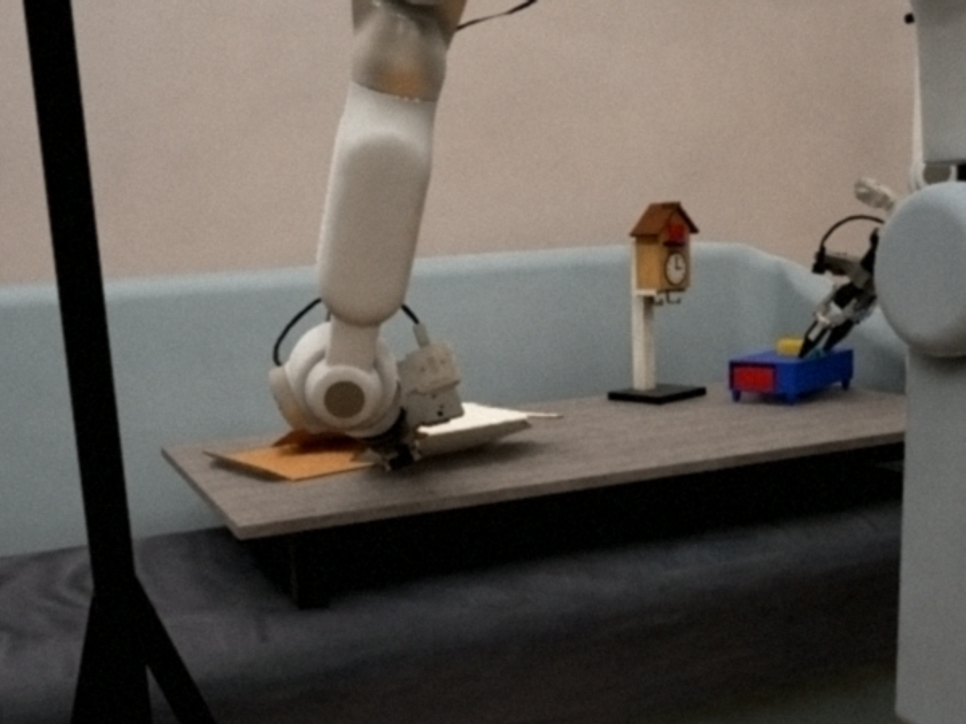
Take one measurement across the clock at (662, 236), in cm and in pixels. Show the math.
Actual size ≈ 12.5 cm
Endpoints: (654, 289), (669, 201)
Size in pixels = sqrt((669 - 654)^2 + (289 - 201)^2) = 89 px
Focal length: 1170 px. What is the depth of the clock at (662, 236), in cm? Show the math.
Distance from the camera = focal length * actual size / size in pixels = 1170 * 12.5 / 89 = 164.3 cm
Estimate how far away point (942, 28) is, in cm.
97.9
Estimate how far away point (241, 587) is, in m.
1.258
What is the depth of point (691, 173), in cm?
219.4
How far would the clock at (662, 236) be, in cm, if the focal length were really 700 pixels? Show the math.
Distance from the camera = focal length * actual size / size in pixels = 700 * 12.5 / 89 = 98.3 cm
